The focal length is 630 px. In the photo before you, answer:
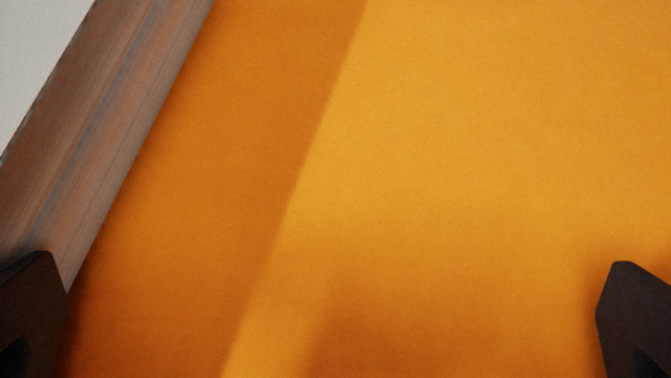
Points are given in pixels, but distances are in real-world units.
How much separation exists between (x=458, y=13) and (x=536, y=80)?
0.99 inches

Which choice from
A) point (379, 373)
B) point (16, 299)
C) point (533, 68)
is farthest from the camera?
point (533, 68)

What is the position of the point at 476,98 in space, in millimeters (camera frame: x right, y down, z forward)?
(32, -21, 144)

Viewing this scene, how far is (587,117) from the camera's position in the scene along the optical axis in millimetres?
142

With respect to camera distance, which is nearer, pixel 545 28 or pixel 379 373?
pixel 379 373

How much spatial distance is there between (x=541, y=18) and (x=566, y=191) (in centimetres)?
4.5

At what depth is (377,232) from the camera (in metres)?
0.131

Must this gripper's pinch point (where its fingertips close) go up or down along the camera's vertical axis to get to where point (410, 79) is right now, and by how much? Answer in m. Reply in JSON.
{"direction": "up", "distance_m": 0.042}

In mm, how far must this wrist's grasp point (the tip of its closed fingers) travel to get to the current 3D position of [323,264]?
15

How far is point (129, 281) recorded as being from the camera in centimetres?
12.7

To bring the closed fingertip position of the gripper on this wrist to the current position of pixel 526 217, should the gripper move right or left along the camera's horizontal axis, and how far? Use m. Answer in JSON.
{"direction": "right", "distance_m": 0.041}

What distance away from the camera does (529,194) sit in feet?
0.442

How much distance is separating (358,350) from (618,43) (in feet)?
0.312

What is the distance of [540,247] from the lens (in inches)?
5.12

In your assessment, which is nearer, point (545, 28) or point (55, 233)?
point (55, 233)

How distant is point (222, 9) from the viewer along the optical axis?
0.153 m

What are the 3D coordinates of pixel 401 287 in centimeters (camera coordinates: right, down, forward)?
(1.3, 2.0, 12.7)

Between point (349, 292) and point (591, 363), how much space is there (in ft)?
0.159

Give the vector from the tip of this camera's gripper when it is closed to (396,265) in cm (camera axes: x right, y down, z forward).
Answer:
(1.3, -0.1, 1.5)

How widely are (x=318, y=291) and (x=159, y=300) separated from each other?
0.103ft

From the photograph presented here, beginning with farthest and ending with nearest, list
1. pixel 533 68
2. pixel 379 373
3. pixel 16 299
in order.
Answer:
pixel 533 68 > pixel 379 373 > pixel 16 299

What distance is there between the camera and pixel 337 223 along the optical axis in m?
0.132

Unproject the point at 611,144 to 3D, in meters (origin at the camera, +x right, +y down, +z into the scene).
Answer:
(0.061, -0.010, 0.140)

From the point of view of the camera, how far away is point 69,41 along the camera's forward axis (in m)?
0.101

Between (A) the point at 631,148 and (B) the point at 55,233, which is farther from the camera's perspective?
(A) the point at 631,148

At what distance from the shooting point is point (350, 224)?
0.432 feet

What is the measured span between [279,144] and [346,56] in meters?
0.028
